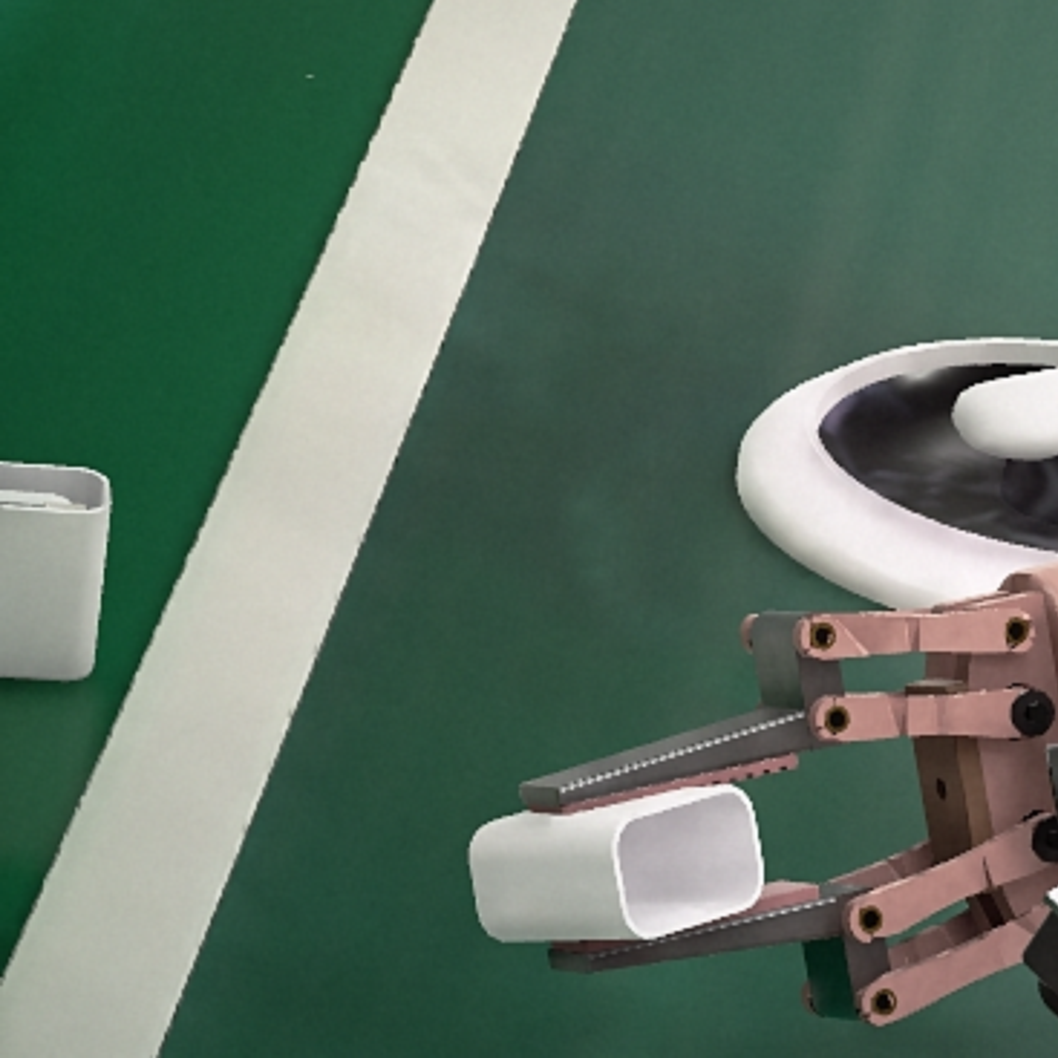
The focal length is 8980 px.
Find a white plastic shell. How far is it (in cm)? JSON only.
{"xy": [704, 834], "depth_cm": 194.0}
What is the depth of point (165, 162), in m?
2.496
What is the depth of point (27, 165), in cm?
248.1
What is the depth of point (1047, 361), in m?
2.388
